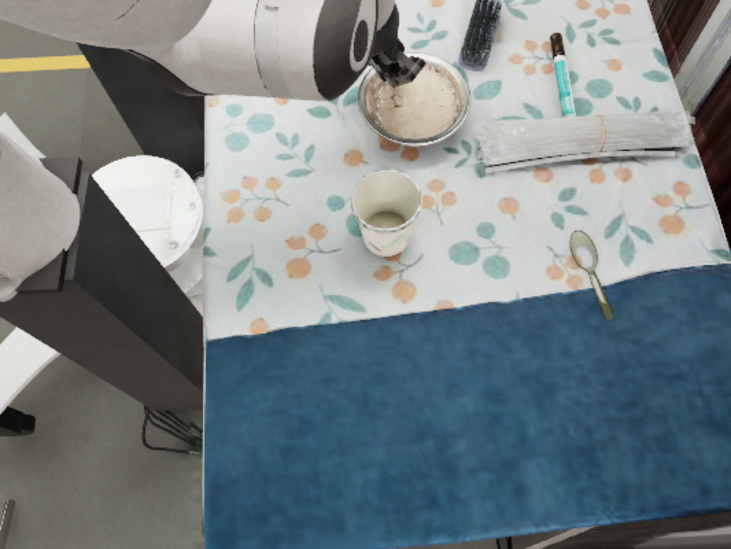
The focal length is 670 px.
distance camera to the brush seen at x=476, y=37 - 84cm
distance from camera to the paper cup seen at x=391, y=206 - 76cm
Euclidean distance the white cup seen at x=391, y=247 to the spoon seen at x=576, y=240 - 21cm
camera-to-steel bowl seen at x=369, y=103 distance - 81cm
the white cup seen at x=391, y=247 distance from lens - 73cm
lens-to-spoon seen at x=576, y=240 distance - 75cm
